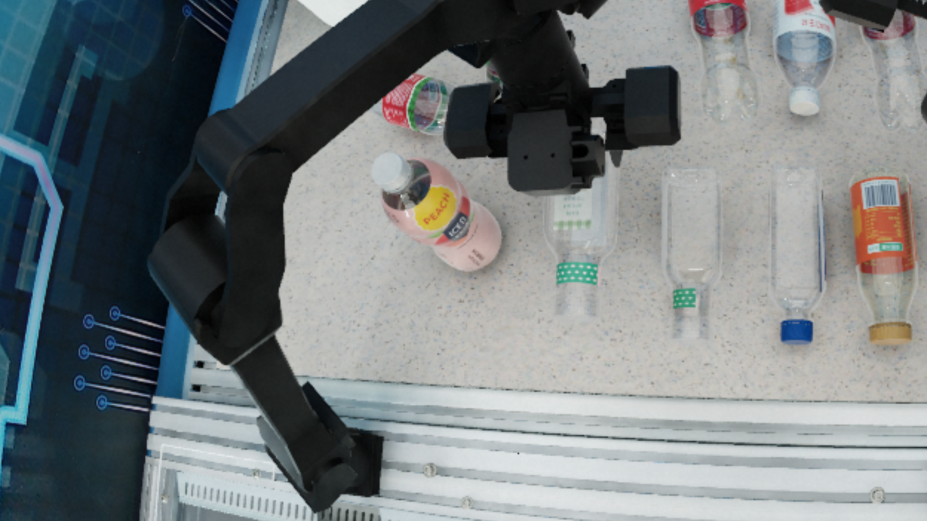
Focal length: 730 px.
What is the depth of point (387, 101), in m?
0.77
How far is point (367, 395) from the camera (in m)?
0.78
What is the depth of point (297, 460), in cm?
58.1
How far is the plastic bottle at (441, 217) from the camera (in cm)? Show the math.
Real size ≈ 6.5 cm
Edge pixels: (420, 243), (466, 188)
Apparent size = √((466 - 420)² + (243 - 188)²) = 72 px
Depth = focal length × real size / apparent size = 730 × 6.5 / 72 = 65.9 cm
